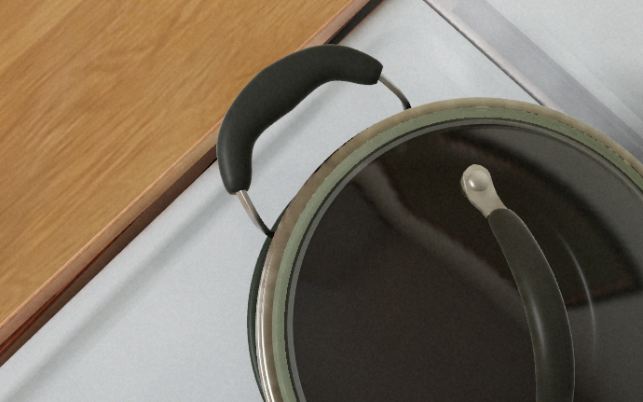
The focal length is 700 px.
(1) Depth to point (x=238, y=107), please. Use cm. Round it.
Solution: About 28 centimeters
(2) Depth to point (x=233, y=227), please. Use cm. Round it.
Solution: About 38 centimeters
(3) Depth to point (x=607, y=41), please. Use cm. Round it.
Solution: About 35 centimeters
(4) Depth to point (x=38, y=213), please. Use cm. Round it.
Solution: About 35 centimeters
